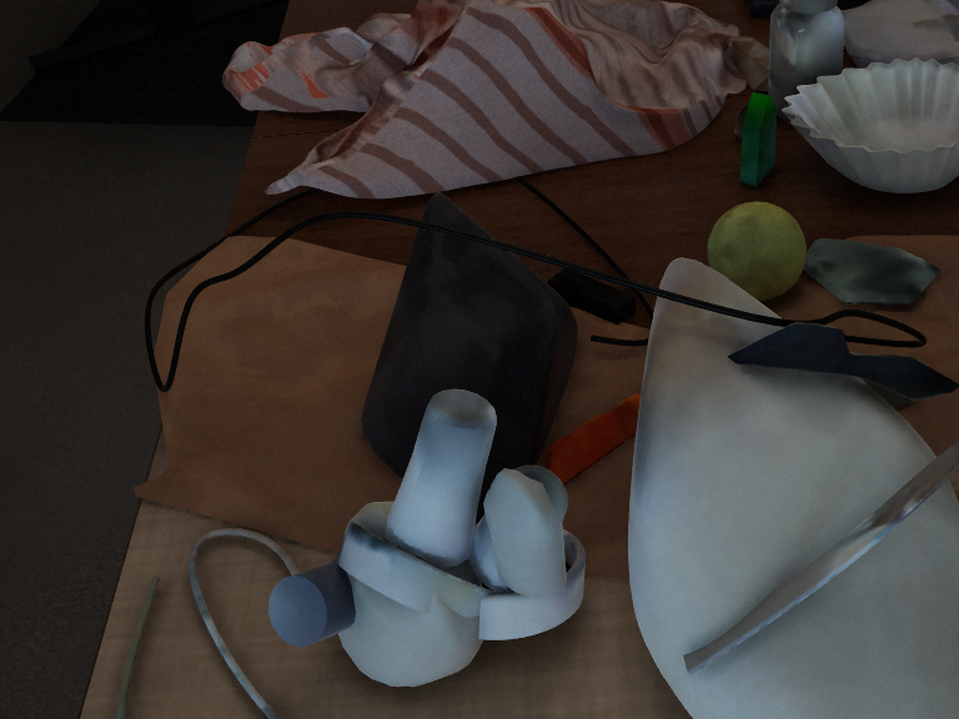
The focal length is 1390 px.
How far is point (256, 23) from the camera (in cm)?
308.1
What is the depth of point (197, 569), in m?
0.759
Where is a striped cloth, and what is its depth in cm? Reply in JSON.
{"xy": [565, 92], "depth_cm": 105.3}
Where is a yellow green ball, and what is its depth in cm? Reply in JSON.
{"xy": [743, 232], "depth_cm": 87.5}
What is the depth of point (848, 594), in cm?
63.7
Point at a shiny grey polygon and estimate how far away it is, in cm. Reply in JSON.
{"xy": [900, 276], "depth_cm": 89.8}
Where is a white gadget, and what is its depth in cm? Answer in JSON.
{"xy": [552, 568], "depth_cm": 64.1}
